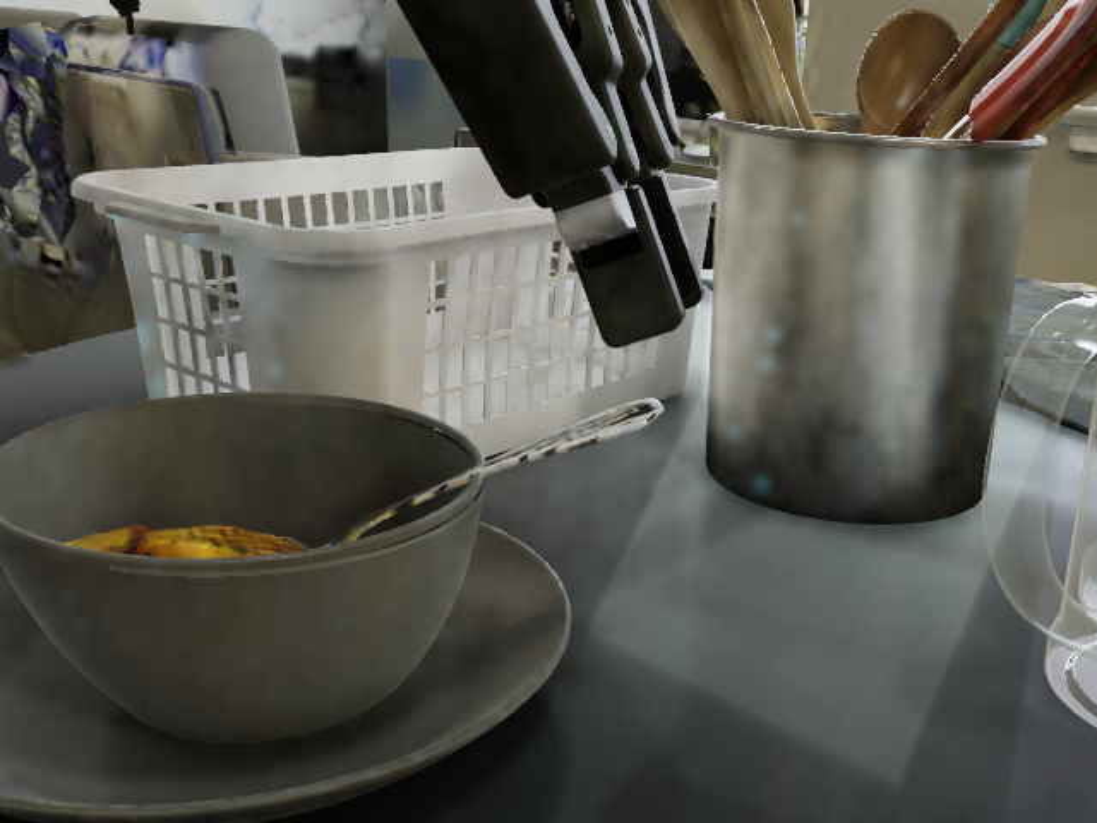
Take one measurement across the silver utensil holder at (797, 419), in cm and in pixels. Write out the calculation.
Real span ≈ 15.8 cm
Edge pixels: (833, 521), (877, 135)
Apparent span = √((877 − 833)² + (521 − 135)²) = 388 px
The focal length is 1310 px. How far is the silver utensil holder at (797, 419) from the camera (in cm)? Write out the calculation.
Depth = focal length × real span / apparent span = 1310 × 15.8 / 388 = 53.3 cm
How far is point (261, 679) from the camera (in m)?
0.33
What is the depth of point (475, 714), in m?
0.37
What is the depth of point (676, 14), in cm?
54.1
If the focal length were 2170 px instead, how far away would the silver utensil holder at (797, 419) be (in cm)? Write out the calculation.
Depth = focal length × real span / apparent span = 2170 × 15.8 / 388 = 88.4 cm
